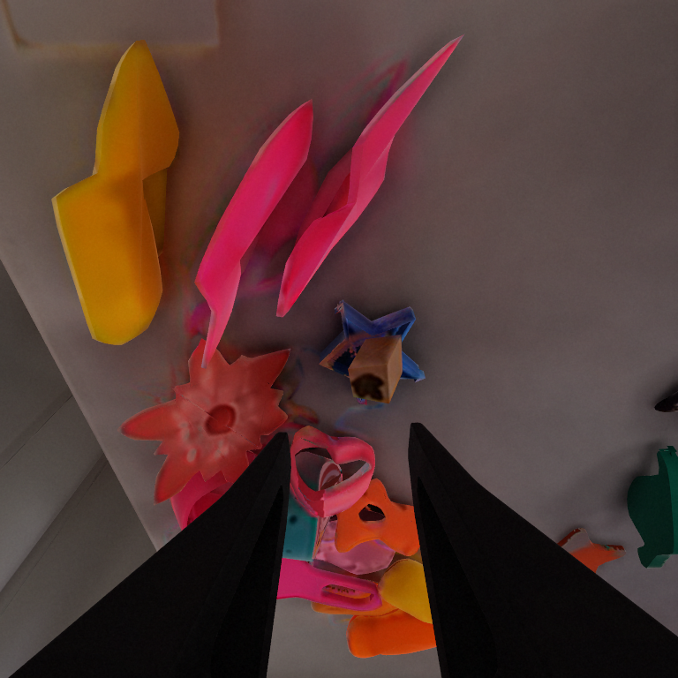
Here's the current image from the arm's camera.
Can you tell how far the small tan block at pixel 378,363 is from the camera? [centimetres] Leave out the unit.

14

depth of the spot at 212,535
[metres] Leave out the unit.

0.07

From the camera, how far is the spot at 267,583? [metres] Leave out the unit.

0.09

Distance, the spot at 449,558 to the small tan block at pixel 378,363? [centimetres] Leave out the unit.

7

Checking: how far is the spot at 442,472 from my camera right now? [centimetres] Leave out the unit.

8

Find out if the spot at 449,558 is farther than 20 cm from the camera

No

